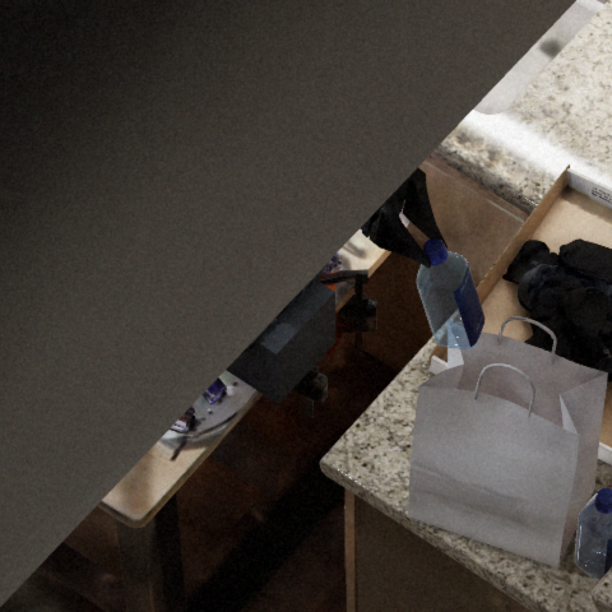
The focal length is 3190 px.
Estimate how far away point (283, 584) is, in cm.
549.0
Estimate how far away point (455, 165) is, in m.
4.932
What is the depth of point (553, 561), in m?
4.488
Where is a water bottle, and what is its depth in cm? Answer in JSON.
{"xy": [439, 300], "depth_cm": 417.1}
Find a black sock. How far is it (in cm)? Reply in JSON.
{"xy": [519, 269], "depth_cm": 477.8}
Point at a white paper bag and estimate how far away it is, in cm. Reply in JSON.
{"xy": [490, 403], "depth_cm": 428.8}
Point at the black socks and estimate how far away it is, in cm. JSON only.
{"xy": [597, 334], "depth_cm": 464.7}
